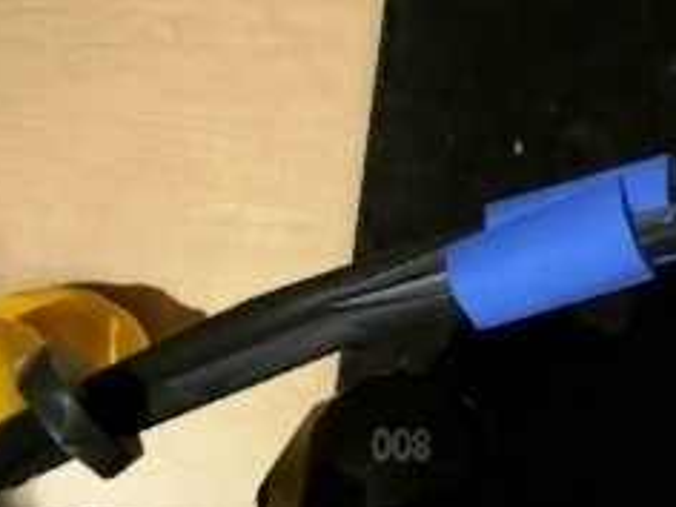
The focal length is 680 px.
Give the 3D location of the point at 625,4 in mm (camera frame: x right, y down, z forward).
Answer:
(116, -97, 272)

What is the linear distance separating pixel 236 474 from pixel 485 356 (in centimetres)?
10.4

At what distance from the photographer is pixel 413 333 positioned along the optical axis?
10.04 inches

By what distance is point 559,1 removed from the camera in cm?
27.4

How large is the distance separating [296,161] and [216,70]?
49mm

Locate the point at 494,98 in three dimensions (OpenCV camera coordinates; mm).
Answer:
(63, -59, 269)

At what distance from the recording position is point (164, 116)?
28.1cm

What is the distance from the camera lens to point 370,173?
26.7 centimetres

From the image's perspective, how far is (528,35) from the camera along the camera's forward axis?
0.27 metres

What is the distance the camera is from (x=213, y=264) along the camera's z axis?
269mm

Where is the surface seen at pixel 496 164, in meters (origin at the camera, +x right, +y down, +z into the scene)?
(0.063, -0.033, 0.264)

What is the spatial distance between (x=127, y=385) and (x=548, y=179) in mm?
222

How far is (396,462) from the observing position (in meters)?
0.14

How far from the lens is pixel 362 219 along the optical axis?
264 mm

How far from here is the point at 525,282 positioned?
0.06 m
